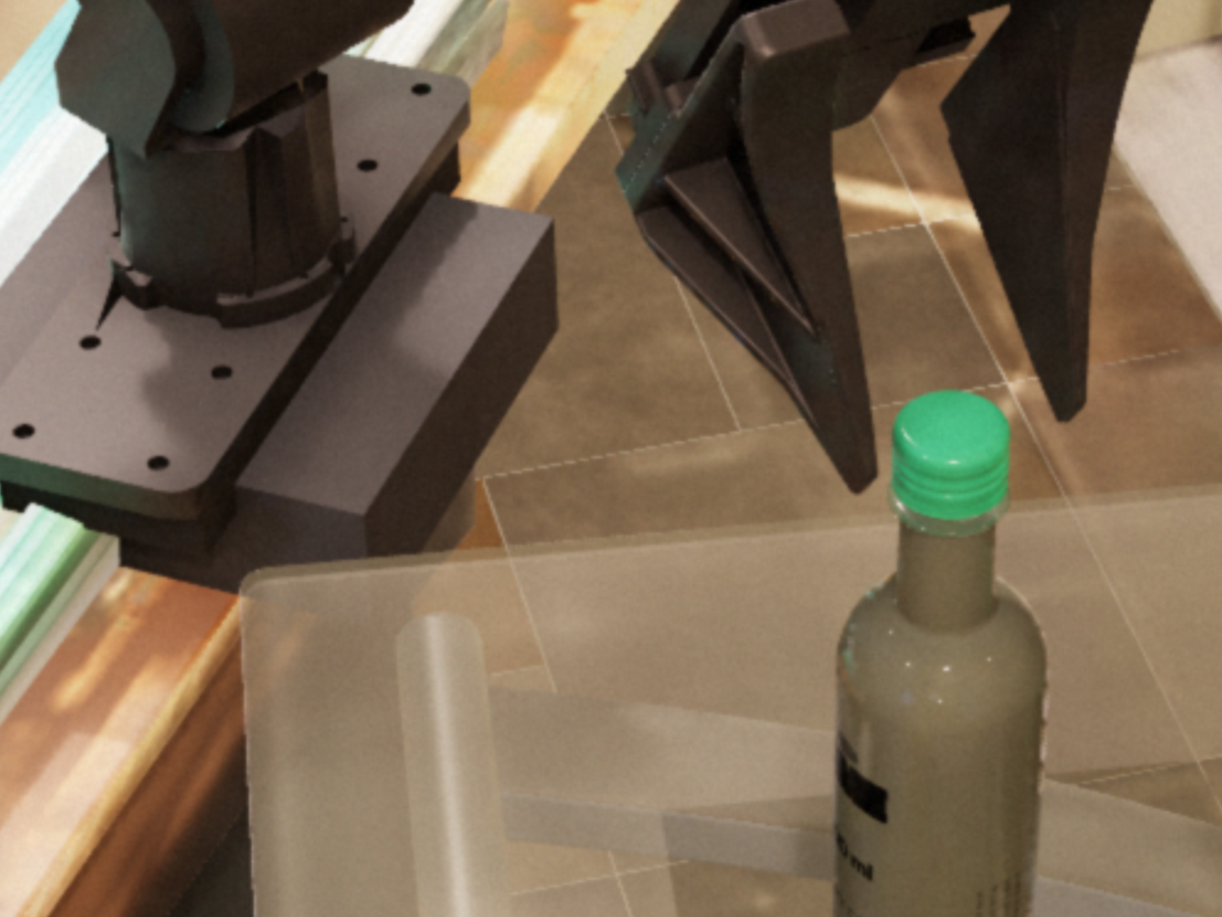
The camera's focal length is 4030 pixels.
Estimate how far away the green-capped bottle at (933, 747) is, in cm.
90.6
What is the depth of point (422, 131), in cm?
118.5
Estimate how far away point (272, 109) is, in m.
1.092
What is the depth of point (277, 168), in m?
1.096
